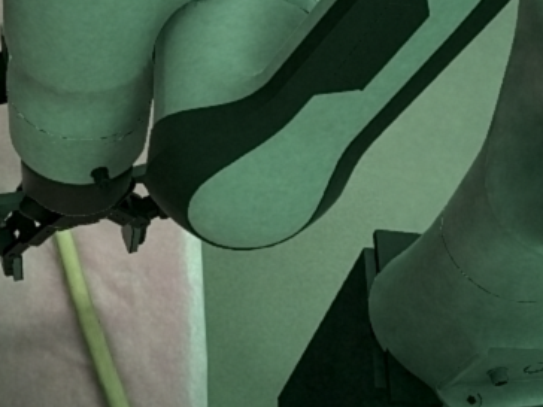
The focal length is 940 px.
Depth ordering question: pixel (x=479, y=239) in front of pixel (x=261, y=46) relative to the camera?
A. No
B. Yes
A. No
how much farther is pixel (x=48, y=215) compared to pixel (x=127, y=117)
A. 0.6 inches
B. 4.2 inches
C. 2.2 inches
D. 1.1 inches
B. 4.2 inches
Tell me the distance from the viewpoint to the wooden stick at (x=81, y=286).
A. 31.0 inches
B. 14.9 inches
A. 31.0 inches
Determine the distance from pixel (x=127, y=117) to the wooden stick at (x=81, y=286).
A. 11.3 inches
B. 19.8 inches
A. 11.3 inches
